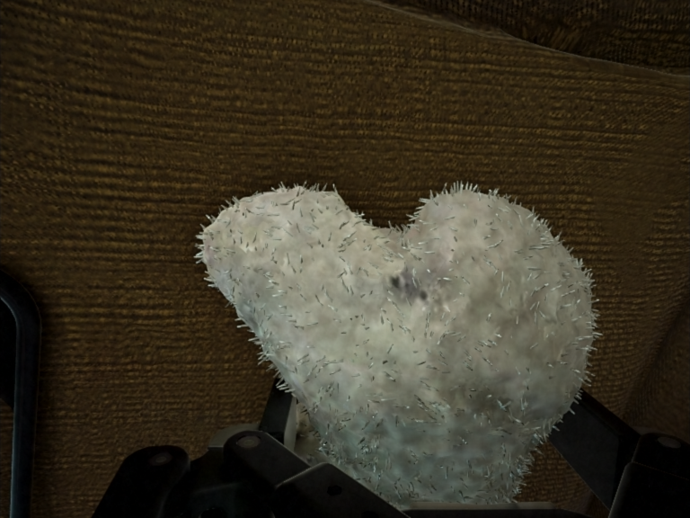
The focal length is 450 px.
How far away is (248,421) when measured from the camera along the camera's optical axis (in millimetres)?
191

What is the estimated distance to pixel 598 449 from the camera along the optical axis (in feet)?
0.407

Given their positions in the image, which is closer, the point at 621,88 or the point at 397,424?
the point at 397,424

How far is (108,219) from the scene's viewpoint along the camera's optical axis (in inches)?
5.80

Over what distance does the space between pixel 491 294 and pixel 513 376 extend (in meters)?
0.021

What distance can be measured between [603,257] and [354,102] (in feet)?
0.428

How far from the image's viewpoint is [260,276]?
0.394ft

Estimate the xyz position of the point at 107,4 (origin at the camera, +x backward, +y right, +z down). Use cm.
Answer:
(-13.3, -7.1, -7.6)

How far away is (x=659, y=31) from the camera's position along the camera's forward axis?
6.91 inches

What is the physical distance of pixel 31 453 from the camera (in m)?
0.168

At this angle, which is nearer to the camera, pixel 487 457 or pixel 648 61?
pixel 487 457

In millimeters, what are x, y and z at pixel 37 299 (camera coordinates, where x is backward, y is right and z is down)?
(-151, -104, 13)

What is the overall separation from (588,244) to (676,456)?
0.109m

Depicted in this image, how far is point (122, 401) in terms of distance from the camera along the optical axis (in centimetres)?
17.3

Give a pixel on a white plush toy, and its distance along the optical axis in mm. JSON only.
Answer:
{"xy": [447, 374], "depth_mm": 110}

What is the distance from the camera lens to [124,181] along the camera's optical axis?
146 millimetres

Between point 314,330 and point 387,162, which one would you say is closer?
point 314,330

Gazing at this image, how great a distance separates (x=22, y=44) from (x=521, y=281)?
0.156 m
